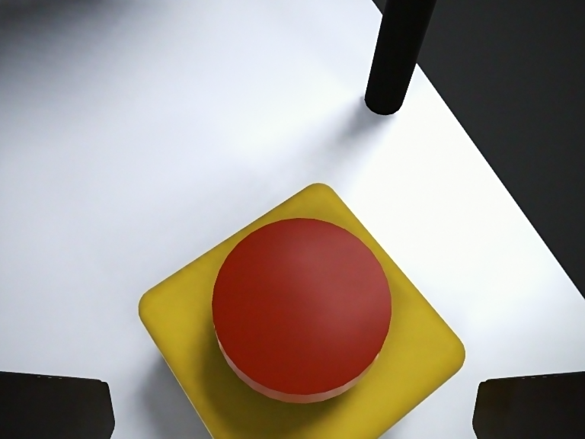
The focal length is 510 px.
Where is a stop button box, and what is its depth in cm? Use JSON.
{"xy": [353, 321], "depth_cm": 11.0}
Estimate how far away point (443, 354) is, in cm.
13.5
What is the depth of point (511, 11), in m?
1.26
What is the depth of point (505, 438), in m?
0.09
